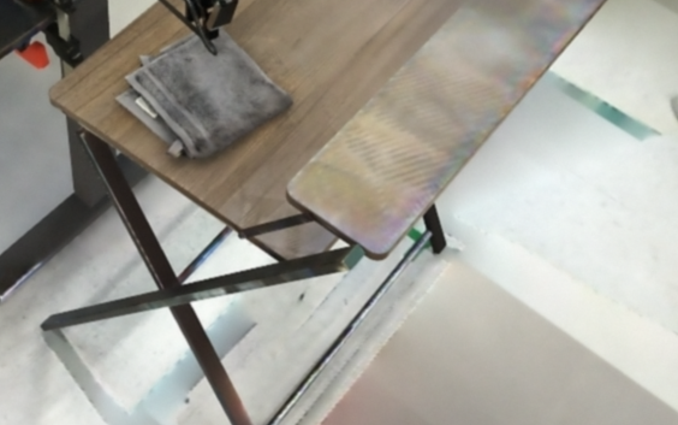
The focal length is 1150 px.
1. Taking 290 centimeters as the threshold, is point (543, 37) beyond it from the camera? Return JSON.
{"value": false}
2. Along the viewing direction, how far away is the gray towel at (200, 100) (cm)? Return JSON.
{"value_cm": 156}
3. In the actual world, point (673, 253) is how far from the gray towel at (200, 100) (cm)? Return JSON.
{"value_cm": 125}
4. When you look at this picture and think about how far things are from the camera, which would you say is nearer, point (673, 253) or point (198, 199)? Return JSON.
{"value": "point (198, 199)"}
